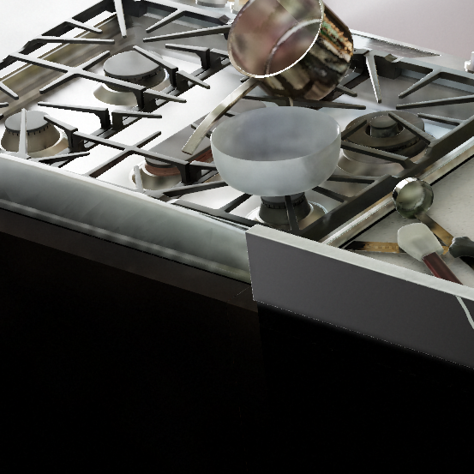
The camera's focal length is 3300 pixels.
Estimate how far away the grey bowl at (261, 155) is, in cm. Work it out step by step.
Real size ≈ 17.3 cm
Edges: (211, 151), (340, 151)
Size in the image = 340 - 211 = 129 px
Depth = focal length * real size / size in the image = 3300 * 17.3 / 129 = 442.6 cm
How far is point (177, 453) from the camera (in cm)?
458.4
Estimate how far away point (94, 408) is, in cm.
465.8
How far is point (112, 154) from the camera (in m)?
4.795
